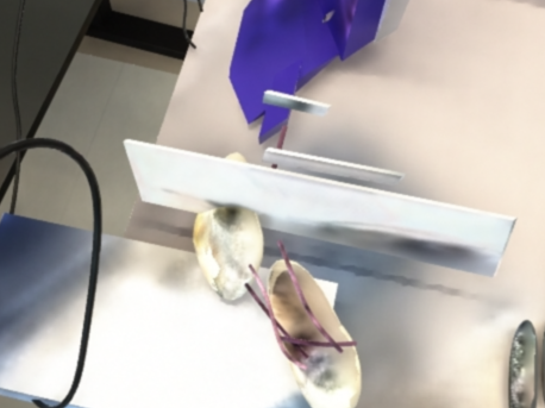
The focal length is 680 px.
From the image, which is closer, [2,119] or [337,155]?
[337,155]

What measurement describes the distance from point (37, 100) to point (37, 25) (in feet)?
0.30

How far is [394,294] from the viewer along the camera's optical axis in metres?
0.47

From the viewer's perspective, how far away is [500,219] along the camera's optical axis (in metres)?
0.37

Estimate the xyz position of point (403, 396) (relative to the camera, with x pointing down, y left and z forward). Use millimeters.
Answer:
(126, -86, 448)

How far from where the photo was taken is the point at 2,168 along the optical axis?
62.0 centimetres

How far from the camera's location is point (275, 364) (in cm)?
41.6

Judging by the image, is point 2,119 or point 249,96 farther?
point 2,119

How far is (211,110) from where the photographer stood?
0.53m

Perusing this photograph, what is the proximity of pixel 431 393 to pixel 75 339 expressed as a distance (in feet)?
0.76

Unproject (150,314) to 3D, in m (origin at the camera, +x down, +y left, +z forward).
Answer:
(0.069, 0.077, 0.426)

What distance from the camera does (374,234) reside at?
0.42 meters

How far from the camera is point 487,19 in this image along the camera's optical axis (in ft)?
1.89

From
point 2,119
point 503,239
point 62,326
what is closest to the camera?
point 503,239

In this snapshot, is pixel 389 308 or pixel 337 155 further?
pixel 337 155

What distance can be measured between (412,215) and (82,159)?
195 mm

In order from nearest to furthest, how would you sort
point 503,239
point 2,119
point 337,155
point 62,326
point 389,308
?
point 503,239
point 62,326
point 389,308
point 337,155
point 2,119

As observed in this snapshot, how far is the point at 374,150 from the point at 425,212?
5.75 inches

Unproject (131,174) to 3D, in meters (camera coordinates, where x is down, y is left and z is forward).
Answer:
(-0.062, 0.293, 1.405)

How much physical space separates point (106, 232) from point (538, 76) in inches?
38.59

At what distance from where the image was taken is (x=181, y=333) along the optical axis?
42.1 cm

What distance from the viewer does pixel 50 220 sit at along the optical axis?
135.5 cm

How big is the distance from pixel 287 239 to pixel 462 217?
146 millimetres
